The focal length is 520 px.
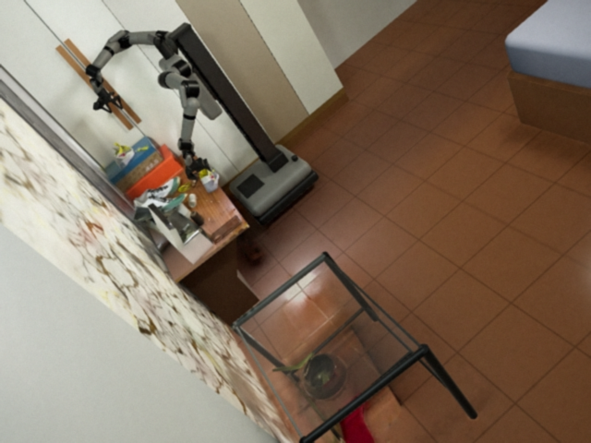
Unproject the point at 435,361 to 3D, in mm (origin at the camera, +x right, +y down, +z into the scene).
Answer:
(438, 438, 1624)

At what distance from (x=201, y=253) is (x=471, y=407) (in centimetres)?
136.9

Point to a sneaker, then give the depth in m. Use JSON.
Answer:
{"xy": [119, 156], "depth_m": 3.084}

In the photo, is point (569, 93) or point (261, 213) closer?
point (569, 93)

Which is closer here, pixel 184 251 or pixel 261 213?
pixel 184 251

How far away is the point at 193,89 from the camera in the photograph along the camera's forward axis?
2504 mm

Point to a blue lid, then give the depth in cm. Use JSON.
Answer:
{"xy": [116, 176], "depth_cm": 311.2}

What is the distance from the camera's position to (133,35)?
2.907m

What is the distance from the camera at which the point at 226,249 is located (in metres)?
2.678

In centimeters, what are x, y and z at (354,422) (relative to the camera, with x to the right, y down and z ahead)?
(23.6, 81.0, 209.3)

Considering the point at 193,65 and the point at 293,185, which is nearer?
the point at 193,65

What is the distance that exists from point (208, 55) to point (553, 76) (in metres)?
1.758

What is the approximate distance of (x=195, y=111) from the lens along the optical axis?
254.4 centimetres

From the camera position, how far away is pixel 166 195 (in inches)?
121.17

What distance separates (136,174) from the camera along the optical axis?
10.375 ft

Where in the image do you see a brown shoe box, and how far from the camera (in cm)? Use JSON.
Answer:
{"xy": [153, 159], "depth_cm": 316.7}

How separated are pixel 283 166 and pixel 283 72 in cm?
69.4

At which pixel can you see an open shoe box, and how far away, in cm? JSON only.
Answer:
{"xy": [175, 219], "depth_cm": 274.0}

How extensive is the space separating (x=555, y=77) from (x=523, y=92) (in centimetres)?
25.6

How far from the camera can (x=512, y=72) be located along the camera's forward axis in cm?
260.3

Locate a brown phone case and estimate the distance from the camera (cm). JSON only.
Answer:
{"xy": [228, 227], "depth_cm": 255.4}

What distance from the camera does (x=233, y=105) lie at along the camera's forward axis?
3.068 metres
